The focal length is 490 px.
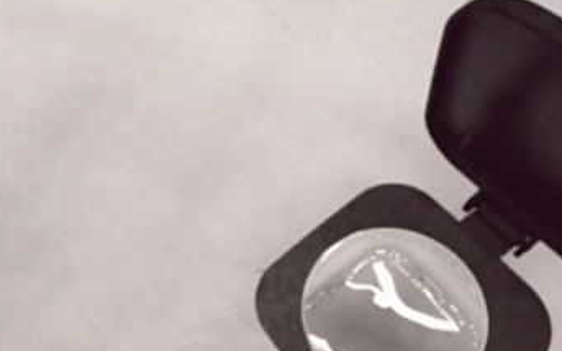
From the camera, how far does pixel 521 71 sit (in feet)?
0.405

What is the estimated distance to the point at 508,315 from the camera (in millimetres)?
162

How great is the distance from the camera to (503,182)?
16.4cm

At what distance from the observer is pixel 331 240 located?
0.178m

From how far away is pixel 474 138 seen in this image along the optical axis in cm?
16.0

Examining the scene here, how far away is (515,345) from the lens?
0.158 meters

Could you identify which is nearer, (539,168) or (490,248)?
(539,168)

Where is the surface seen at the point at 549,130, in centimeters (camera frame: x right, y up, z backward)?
(6.2, 1.0, -13.0)

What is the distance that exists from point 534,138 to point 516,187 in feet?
0.090

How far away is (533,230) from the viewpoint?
0.162 metres

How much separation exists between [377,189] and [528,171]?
0.159 feet

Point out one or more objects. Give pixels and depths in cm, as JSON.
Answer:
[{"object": "clear jar", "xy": [398, 322], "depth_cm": 23.4}]

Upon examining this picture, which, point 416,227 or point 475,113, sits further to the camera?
point 416,227

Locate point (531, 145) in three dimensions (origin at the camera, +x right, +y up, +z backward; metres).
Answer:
(0.063, 0.007, -0.140)

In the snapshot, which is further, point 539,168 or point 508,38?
point 539,168

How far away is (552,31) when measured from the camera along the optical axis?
104 mm

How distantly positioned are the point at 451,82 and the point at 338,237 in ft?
0.205
